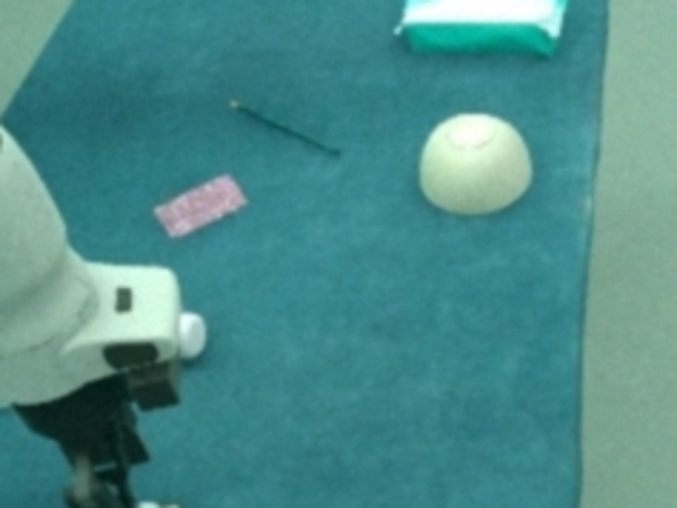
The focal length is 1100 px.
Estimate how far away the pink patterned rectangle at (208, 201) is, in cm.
111.3
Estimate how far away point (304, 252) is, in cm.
106.1
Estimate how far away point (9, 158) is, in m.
0.585
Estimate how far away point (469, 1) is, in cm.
123.3
